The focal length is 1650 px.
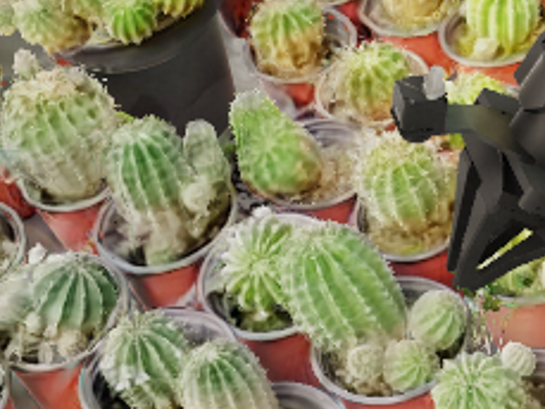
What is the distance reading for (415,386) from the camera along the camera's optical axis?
1.115 metres

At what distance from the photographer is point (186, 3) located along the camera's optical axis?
1329mm

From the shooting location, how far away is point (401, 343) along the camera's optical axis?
3.685 feet

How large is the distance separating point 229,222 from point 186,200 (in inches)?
1.67

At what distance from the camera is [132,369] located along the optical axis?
3.739ft

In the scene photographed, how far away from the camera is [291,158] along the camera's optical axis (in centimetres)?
126.2

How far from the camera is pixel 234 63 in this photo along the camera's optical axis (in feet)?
5.059

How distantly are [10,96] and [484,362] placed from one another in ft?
1.540

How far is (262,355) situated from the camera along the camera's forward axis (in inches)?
47.85

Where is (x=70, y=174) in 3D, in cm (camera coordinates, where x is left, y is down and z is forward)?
(16.2, -2.4, 132.1)

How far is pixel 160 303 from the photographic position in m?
1.291

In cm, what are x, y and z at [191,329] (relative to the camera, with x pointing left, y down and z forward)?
(5.9, 9.1, 120.1)

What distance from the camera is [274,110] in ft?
4.158

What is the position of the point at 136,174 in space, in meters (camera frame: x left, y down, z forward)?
(0.101, -0.022, 1.234)
